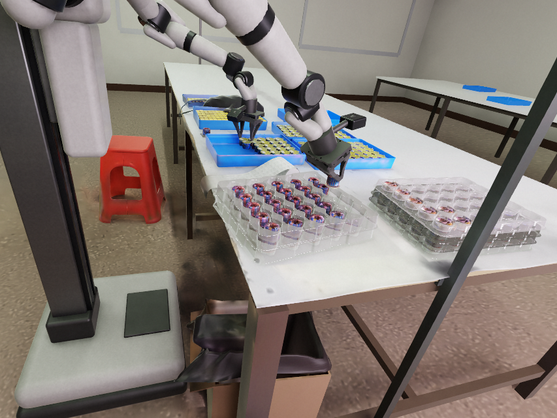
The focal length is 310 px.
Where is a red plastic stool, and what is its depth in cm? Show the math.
Pixel: (130, 153)
Edges: (132, 214), (133, 135)
Size in pixels = √((133 - 132)² + (214 - 135)²) = 79 px
Actual size ≈ 49.9 cm
Distance = focal length · actual size / size in pixels = 310 · 49.9 / 79 = 195.8 cm
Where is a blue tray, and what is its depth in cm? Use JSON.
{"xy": [384, 163], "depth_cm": 110.6}
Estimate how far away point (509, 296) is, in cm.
167.6
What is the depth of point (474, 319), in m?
1.514
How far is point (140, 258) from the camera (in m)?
1.686
